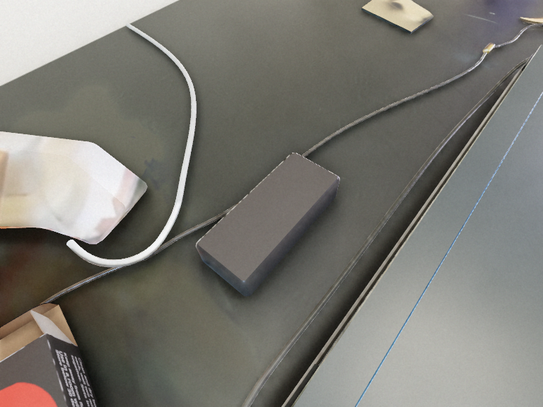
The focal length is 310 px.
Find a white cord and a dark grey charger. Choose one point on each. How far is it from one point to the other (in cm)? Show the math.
White cord: at (185, 164), depth ≈ 26.8 cm
Dark grey charger: at (297, 184), depth ≈ 22.7 cm
Difference in the image plane ≈ 9.4 cm
Depth difference = 26.8 − 22.7 = 4.1 cm
Total distance = √(difference in the image plane² + depth difference²) = √(9.4² + 4.1²) = 10.3 cm
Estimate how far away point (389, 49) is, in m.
0.37
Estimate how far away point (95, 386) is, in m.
0.18
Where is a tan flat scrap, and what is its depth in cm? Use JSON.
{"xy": [402, 14], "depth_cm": 41.1}
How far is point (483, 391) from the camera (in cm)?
13.3
